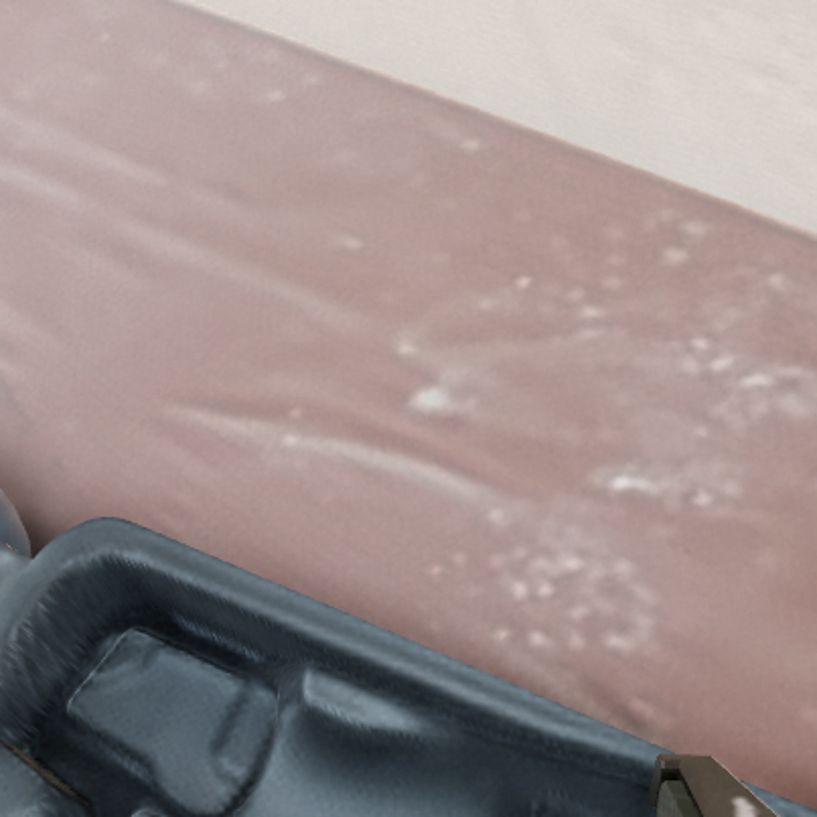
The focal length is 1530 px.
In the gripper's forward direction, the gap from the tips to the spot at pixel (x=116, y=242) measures twenty-three centimetres.
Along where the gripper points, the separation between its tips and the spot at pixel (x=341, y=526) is fourteen centimetres.
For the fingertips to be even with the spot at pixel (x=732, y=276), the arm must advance seventeen centimetres.
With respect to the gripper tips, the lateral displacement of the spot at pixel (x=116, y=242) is three centimetres to the left.
